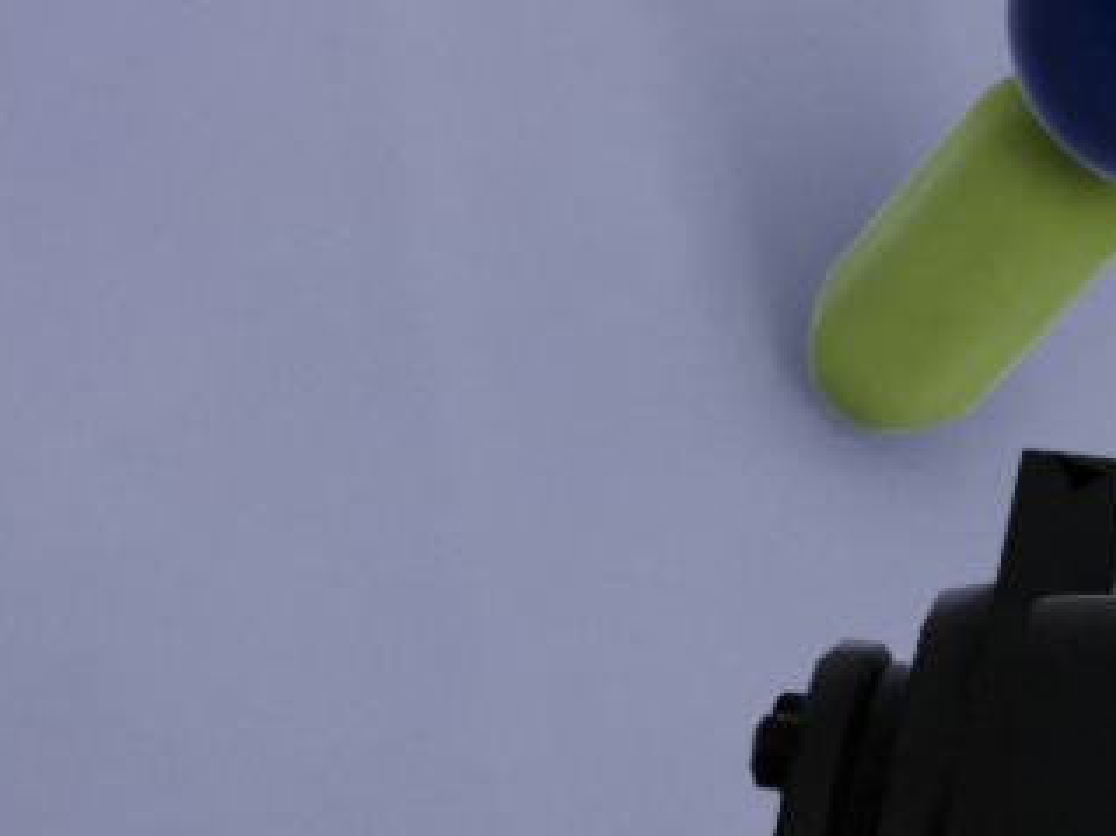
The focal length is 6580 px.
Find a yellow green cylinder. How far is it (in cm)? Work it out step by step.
Pixel: (949, 295)
Edges: (883, 206), (1034, 339)
Apparent span = sqrt((1034 - 883)^2 + (339 - 206)^2) = 201 px
True span: about 2.1 cm
Distance from the camera = focal length * true span / apparent span = 6580 * 2.1 / 201 = 68.7 cm
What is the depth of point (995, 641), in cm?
33.0
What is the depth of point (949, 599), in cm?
33.9
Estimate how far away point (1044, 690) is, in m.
0.265
